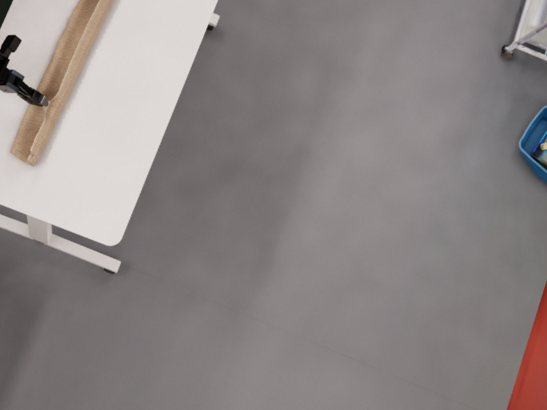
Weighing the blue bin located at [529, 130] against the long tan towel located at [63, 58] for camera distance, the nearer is the long tan towel.
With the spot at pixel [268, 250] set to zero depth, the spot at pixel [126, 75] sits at -0.76 metres.
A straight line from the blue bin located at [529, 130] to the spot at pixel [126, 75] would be 1.74 metres long.
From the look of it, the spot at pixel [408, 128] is 5.40 metres from the camera.
